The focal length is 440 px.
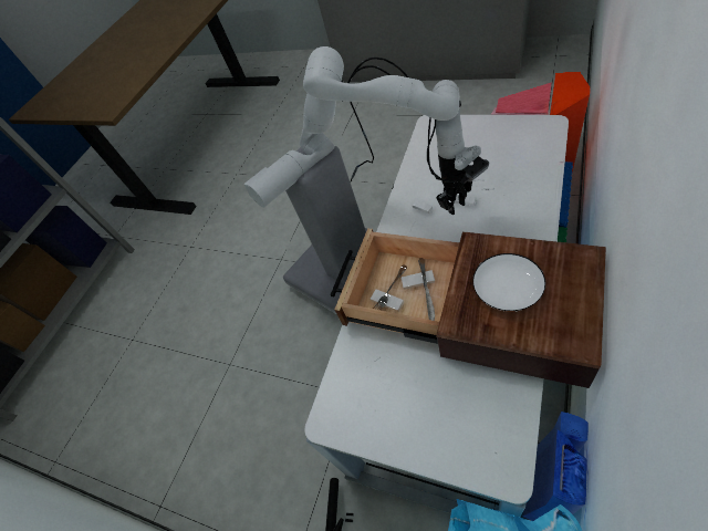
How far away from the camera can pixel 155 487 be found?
174.4 cm

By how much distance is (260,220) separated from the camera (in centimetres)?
250.3

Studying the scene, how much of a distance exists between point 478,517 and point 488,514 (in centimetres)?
2.4

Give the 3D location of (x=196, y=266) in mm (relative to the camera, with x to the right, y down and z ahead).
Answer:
(-859, 3, 2409)

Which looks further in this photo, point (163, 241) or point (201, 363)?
point (163, 241)

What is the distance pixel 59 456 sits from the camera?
192.1 cm

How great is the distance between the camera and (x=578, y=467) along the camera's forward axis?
105.6cm

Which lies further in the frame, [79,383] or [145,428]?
[79,383]

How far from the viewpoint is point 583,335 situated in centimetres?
104.7

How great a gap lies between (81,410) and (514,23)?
2978mm

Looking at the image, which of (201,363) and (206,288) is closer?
(201,363)

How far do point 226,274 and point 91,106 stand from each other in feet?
3.46

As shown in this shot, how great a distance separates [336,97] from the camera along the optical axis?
1.11 metres

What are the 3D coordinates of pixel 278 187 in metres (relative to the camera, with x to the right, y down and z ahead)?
(-0.245, -0.252, 1.429)

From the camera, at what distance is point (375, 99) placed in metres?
1.11

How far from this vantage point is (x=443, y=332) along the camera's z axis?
3.721ft

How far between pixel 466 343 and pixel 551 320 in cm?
21.3
